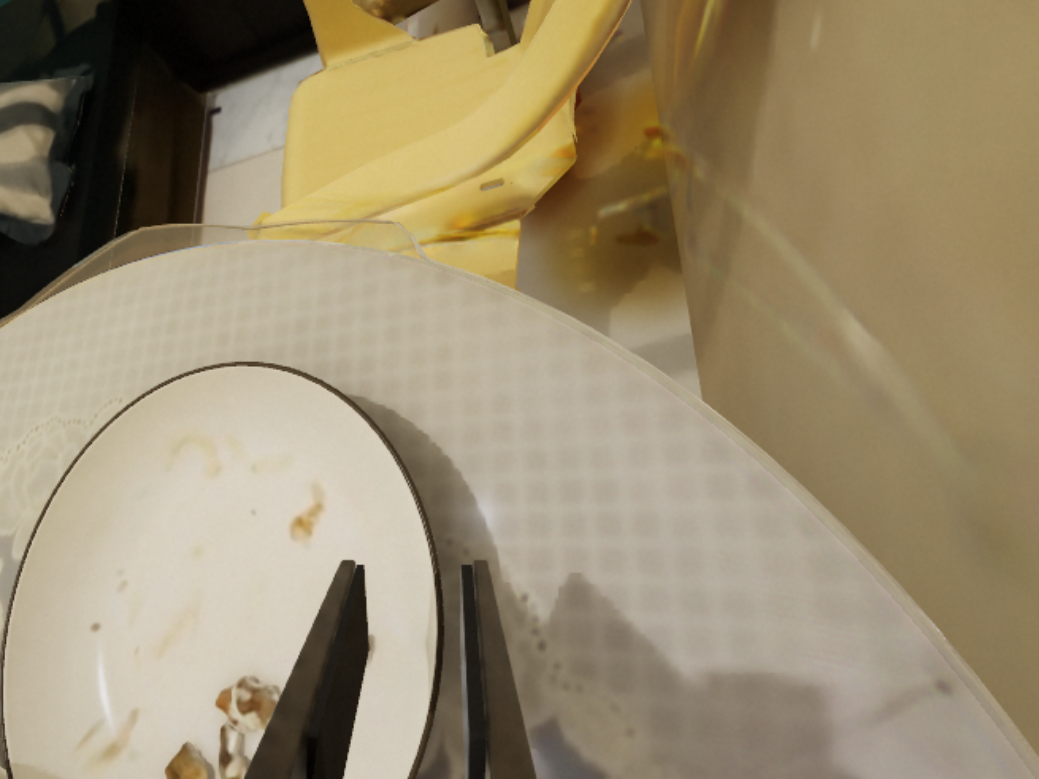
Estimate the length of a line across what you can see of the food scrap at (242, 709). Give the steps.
Real span ≈ 1.9 cm
Edge pixels: (234, 727), (255, 682)
Span in the image = √((255 - 234)² + (727 - 682)²) = 50 px
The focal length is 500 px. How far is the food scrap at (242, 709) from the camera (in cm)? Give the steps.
Distance from the camera = focal length × real span / span in the image = 500 × 1.9 / 50 = 19.0 cm
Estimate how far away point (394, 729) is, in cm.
17.0
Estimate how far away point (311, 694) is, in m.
0.093
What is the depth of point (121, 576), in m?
0.236
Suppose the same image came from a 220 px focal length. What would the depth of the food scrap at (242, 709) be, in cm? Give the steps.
Distance from the camera = focal length × real span / span in the image = 220 × 1.9 / 50 = 8.4 cm
